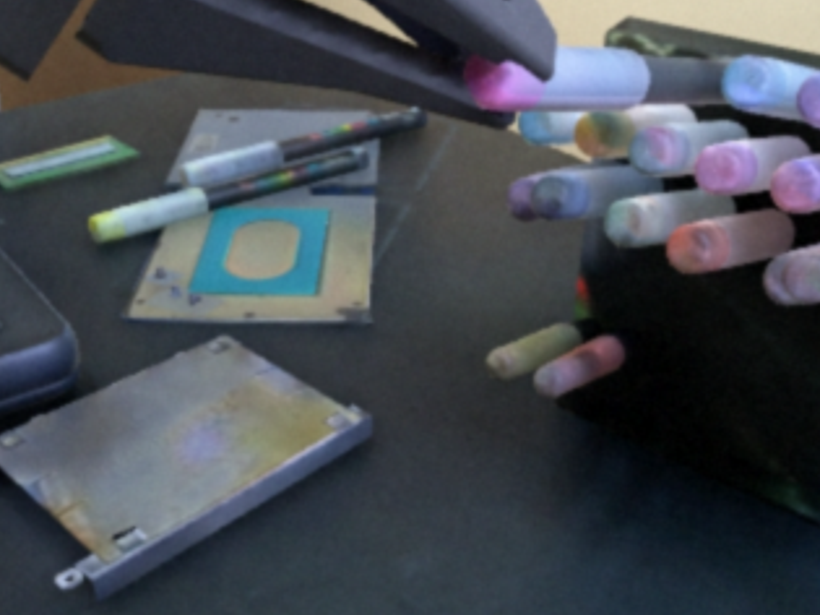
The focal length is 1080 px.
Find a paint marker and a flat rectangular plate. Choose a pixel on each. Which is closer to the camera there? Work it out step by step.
Paint marker: at (568, 87), depth ≈ 20.6 cm
Flat rectangular plate: at (246, 251), depth ≈ 45.0 cm
Compare the depths: 20.6 < 45.0
Closer to the camera: paint marker
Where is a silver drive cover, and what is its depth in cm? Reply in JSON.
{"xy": [175, 462], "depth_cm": 31.9}
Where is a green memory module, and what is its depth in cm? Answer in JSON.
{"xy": [37, 175], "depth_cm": 50.9}
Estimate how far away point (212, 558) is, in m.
0.298
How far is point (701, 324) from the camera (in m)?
0.327
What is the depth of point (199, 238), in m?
0.459
